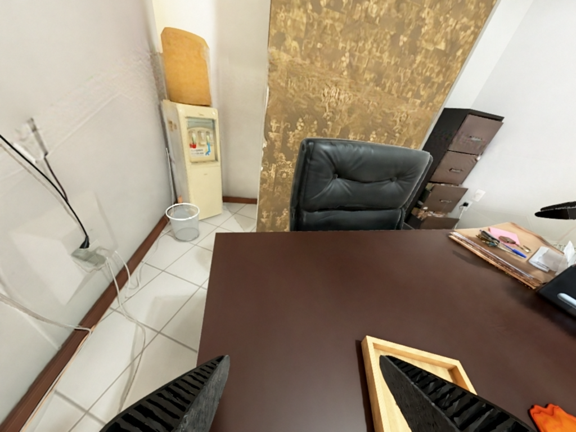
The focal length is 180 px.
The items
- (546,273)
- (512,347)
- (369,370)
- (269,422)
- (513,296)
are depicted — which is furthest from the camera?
(546,273)

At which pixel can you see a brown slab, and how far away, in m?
(540, 284), 0.510 m

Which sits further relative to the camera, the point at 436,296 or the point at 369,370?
the point at 436,296

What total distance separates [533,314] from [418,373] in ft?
2.147

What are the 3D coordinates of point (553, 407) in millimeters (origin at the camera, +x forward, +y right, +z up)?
(278, 408, -295)

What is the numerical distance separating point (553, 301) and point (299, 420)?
730 mm

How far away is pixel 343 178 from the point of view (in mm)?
599

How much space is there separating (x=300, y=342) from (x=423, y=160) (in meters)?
0.688

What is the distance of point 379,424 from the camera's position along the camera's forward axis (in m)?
0.224

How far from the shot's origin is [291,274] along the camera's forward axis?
0.423m

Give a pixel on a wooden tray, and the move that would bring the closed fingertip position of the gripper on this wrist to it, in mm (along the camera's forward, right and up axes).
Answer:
(390, 345), offset (176, 158, -127)

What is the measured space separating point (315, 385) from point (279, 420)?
6.2 centimetres

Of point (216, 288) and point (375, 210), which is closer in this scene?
point (216, 288)

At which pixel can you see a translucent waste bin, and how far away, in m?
(187, 225), 1.451 m

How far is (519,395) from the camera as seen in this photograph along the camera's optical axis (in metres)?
0.289

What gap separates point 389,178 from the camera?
0.654 metres

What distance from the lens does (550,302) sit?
1.587ft

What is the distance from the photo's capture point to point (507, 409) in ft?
0.888

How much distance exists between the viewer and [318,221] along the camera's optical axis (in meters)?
0.653

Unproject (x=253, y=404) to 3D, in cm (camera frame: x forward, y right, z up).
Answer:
(23.2, -4.4, -24.2)
